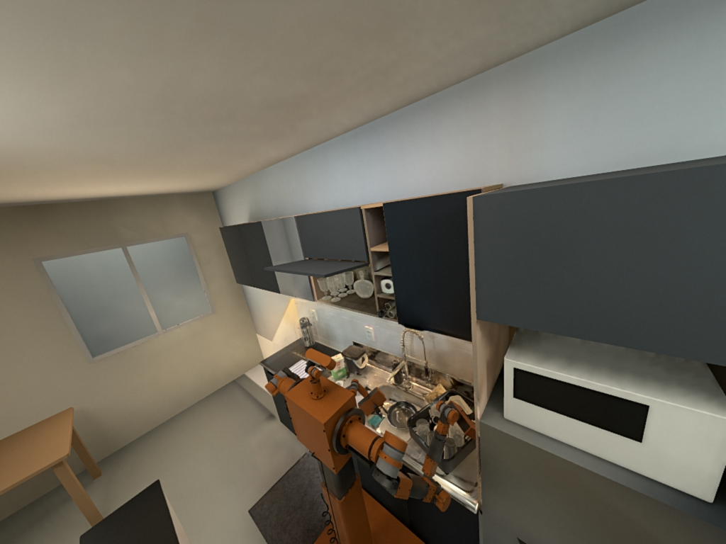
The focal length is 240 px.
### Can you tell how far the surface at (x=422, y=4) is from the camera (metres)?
0.58

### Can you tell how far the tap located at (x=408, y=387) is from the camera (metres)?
1.73

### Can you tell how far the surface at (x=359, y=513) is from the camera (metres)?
1.19

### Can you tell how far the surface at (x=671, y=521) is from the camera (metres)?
0.62

